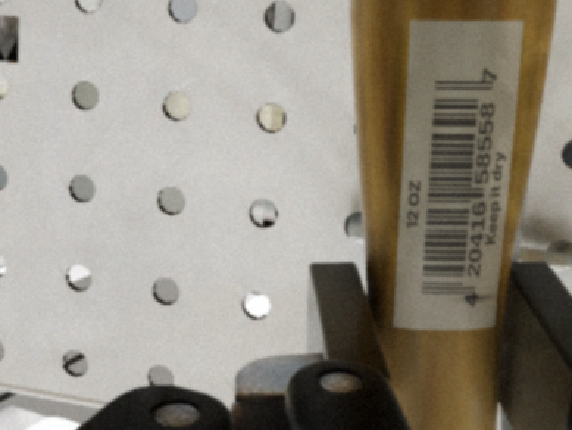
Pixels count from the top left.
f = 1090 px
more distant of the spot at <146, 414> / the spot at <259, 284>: the spot at <259, 284>
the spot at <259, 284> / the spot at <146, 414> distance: 17.3 centimeters
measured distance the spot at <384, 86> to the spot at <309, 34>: 12.7 centimeters
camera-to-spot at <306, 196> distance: 27.9 centimeters
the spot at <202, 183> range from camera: 28.4 centimeters
